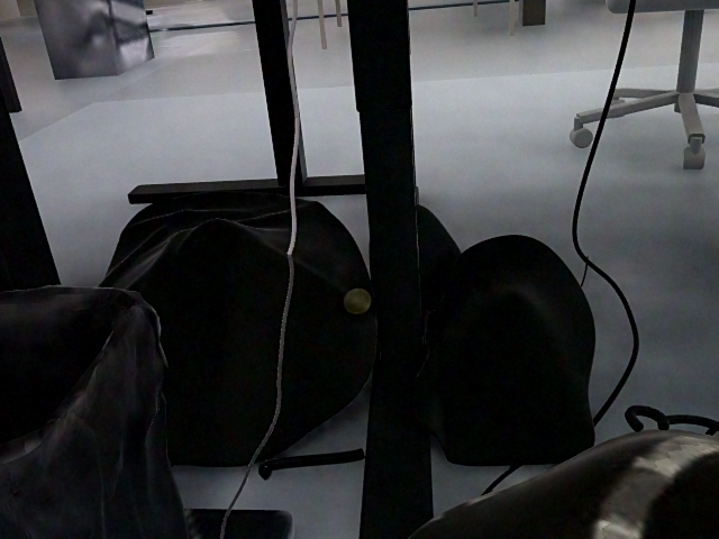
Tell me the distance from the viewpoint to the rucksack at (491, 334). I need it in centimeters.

95.7cm.

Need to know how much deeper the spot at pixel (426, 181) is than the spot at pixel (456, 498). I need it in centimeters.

108.4cm.

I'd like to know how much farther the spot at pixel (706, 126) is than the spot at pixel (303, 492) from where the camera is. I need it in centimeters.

129.3cm.

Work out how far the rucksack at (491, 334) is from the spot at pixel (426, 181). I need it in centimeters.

106.4cm.

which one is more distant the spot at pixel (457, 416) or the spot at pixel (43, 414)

The spot at pixel (457, 416).

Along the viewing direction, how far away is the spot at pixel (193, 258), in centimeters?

93.5cm.

